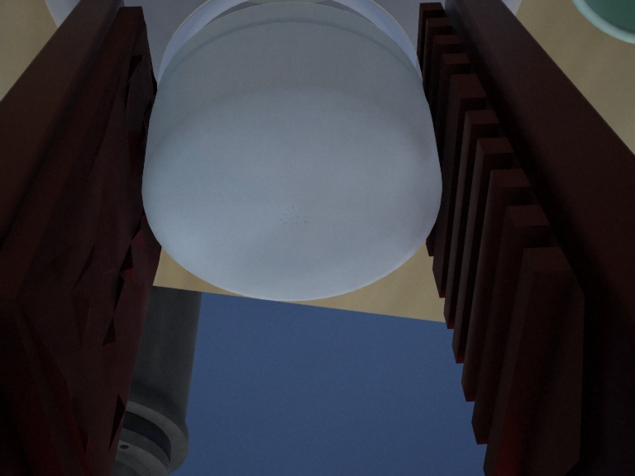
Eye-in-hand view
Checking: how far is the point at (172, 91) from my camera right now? 6.0 cm.
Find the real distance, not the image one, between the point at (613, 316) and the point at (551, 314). 0.5 cm.
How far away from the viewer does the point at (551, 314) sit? 4.0 cm.
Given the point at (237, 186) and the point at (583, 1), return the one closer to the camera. The point at (237, 186).
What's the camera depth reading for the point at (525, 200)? 4.5 cm.
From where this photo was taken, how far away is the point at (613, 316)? 3.6 cm.
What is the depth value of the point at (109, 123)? 5.4 cm.
